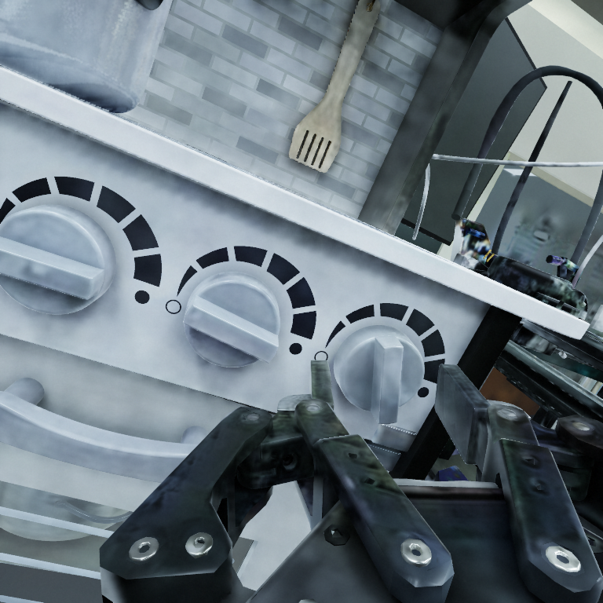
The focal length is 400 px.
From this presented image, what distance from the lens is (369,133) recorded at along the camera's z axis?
415 millimetres

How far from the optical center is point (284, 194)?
0.484ft

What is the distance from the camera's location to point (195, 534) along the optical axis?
0.075 meters

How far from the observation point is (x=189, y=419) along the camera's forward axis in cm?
19.4

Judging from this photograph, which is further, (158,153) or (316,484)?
(158,153)

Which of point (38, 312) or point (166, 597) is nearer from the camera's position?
point (166, 597)

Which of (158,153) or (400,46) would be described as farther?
(400,46)

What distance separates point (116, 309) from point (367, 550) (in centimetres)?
13.8

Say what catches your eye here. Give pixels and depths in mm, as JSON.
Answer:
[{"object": "wooden spatula", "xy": [331, 109], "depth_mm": 391}]

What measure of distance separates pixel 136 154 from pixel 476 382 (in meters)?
0.179

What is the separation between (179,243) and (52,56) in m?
0.079

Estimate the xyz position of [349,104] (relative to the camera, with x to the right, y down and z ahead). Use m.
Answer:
(0.049, -0.201, 0.404)

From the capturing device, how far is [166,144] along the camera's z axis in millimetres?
137

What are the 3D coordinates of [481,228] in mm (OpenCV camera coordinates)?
(207, -83, 455)

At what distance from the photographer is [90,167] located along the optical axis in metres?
0.150

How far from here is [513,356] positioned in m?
0.311

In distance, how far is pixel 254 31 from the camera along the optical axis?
37.3cm

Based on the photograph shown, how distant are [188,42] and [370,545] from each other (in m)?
0.429
